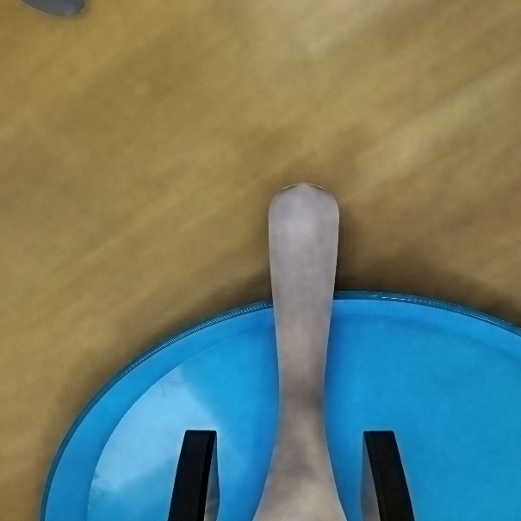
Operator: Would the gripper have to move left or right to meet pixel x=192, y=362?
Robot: left
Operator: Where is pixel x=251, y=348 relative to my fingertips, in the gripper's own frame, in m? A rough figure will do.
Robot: left 0.01, up 0.01 and forward 0.03
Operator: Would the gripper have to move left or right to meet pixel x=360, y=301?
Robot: right
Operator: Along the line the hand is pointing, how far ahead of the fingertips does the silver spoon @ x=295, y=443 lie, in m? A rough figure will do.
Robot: 0.02
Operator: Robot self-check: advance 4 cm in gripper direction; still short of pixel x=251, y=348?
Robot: nope
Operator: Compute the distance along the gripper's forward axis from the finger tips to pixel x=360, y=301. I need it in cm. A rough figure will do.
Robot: 2
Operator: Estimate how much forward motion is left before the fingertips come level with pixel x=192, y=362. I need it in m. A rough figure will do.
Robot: 0.03
